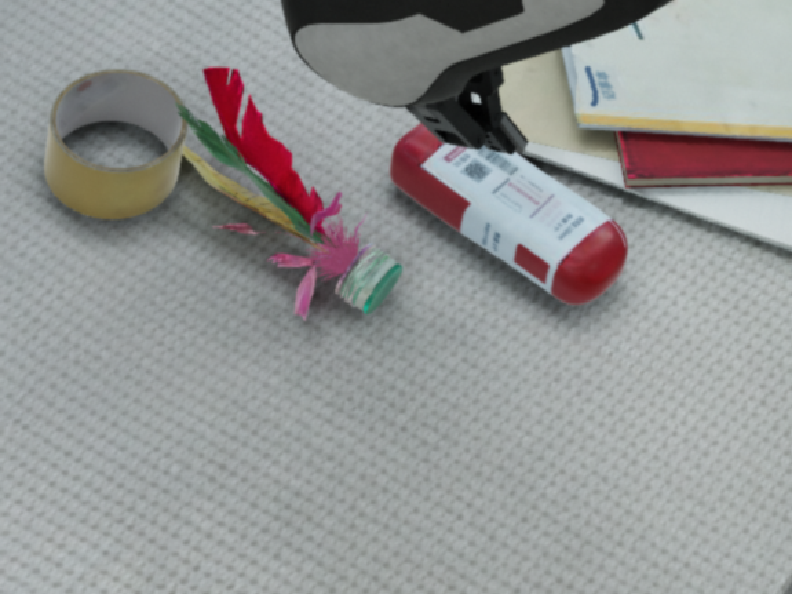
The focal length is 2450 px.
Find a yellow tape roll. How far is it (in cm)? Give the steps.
Position in the image: (116, 185)
Endpoints: (106, 219), (125, 69)
Span in pixels = sqrt((125 - 106)**2 + (219 - 69)**2) = 151 px
Actual span ~ 9.5 cm
Depth = focal length * actual span / span in pixels = 2450 * 9.5 / 151 = 154.1 cm
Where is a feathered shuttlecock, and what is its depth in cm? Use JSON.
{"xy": [367, 277], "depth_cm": 146.8}
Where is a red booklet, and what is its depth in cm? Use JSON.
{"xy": [751, 166], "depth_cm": 158.0}
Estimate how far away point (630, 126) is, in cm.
157.9
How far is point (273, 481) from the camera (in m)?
1.417
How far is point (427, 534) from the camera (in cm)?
140.7
